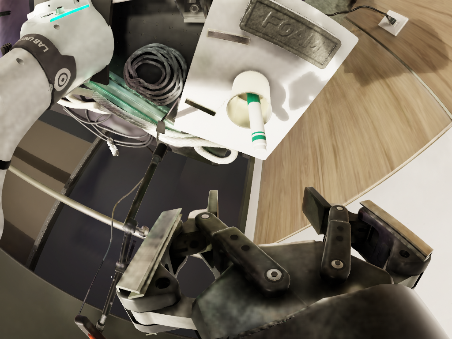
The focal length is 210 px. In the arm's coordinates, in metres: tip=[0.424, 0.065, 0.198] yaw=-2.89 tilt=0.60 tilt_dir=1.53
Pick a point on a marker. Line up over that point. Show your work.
Marker: at (258, 121)
Spot straight below the gripper: (267, 101)
Offset right in the picture ≈ -0.008 m
Offset up in the picture ≈ -0.027 m
Picture right, in the arm's axes = (cos(yaw), sin(yaw)) = (cos(-2.89), sin(-2.89)) = (-0.969, -0.249)
Picture up, in the arm's axes = (-sin(yaw), cos(yaw)) = (0.249, -0.969)
Move = offset right * picture right + offset up * picture up = -0.008 * (-0.969, -0.249) + (-0.027) * (0.249, -0.969) = (0.001, 0.028) m
New position = tip + move = (0.424, 0.065) + (0.001, 0.028) = (0.425, 0.093) m
Distance to move = sqrt(0.001^2 + 0.028^2) = 0.028 m
Lined up to begin with (within 0.02 m)? 0.028 >= 0.02, so no
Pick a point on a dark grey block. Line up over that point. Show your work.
Dark grey block: at (290, 34)
Spot straight below the gripper: (267, 101)
Offset right in the picture ≈ 0.021 m
Offset up in the picture ≈ 0.078 m
Picture right, in the arm's axes = (cos(yaw), sin(yaw)) = (cos(-2.89), sin(-2.89)) = (-0.969, -0.249)
Picture up, in the arm's axes = (-sin(yaw), cos(yaw)) = (0.249, -0.969)
Move = offset right * picture right + offset up * picture up = 0.021 * (-0.969, -0.249) + 0.078 * (0.249, -0.969) = (-0.001, -0.081) m
New position = tip + move = (0.424, 0.065) + (-0.001, -0.081) = (0.423, -0.016) m
Distance to move = sqrt((-0.001)^2 + (-0.081)^2) = 0.081 m
Lined up to begin with (within 0.02 m)? 0.081 >= 0.02, so no
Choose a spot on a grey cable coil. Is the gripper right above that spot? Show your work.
Grey cable coil: at (135, 82)
Spot straight below the gripper: (267, 101)
Offset right in the picture ≈ -0.250 m
Offset up in the picture ≈ -0.036 m (as if seen from straight overhead; perspective puts the point's pixel above the landing spot)
Picture right, in the arm's axes = (cos(yaw), sin(yaw)) = (cos(-2.89), sin(-2.89)) = (-0.969, -0.249)
Picture up, in the arm's axes = (-sin(yaw), cos(yaw)) = (0.249, -0.969)
Move = offset right * picture right + offset up * picture up = -0.250 * (-0.969, -0.249) + (-0.036) * (0.249, -0.969) = (0.233, 0.097) m
New position = tip + move = (0.424, 0.065) + (0.233, 0.097) = (0.657, 0.162) m
Distance to move = sqrt(0.233^2 + 0.097^2) = 0.252 m
Lined up (within 0.02 m)? 0.252 >= 0.02, so no
